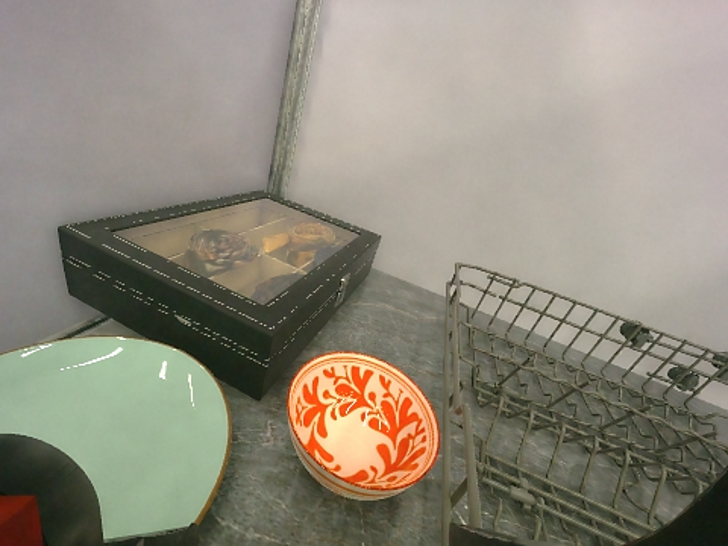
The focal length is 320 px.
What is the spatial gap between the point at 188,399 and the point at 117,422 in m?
0.05

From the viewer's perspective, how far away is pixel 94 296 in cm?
30.3

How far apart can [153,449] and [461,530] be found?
0.21 metres

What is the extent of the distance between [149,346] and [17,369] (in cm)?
8.4

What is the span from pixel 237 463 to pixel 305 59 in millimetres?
554

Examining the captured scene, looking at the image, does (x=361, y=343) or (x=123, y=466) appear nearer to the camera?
(x=123, y=466)

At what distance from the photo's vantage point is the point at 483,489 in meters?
0.28

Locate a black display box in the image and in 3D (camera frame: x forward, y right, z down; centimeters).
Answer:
(197, 287), at (26.9, -14.7, 1.3)

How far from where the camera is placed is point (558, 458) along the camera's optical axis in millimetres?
332

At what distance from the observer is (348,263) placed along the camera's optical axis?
0.41m

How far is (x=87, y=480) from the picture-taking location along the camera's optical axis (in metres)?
0.02

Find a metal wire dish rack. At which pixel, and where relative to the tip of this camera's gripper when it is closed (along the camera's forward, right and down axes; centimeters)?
(520, 490), offset (16.1, 14.2, 9.5)

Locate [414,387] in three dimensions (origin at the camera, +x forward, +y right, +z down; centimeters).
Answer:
(27.2, 4.2, 9.8)

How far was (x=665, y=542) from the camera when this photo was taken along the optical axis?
0.137ft

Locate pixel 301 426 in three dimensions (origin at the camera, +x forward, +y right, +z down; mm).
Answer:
(240, -50, 119)

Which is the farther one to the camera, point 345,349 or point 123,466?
point 345,349

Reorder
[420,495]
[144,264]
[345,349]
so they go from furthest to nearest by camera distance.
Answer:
1. [345,349]
2. [144,264]
3. [420,495]

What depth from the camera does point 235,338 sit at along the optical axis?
0.26 meters

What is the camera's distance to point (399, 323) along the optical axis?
1.525 ft
